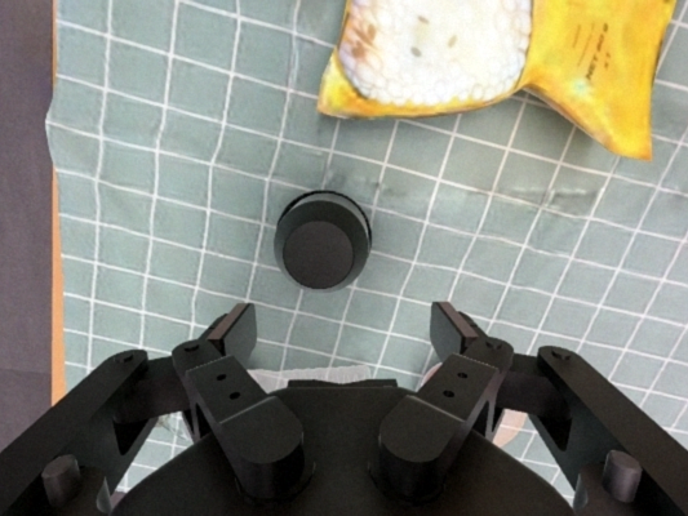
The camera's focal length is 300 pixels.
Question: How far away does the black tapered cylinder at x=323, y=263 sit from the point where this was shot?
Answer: The camera is 20.5 centimetres from the black tapered cylinder at x=323, y=263.

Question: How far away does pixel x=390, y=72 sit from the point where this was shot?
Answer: The camera is 20.1 centimetres from pixel x=390, y=72.

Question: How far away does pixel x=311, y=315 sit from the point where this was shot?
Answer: The camera is 29.5 centimetres from pixel x=311, y=315.

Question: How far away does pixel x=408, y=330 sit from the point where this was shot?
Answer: The camera is 29.8 centimetres from pixel x=408, y=330.

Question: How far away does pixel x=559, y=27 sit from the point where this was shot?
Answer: The camera is 18.8 centimetres from pixel x=559, y=27.

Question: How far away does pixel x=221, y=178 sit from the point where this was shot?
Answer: The camera is 26.2 centimetres from pixel x=221, y=178.

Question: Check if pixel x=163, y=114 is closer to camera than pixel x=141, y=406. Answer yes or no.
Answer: no

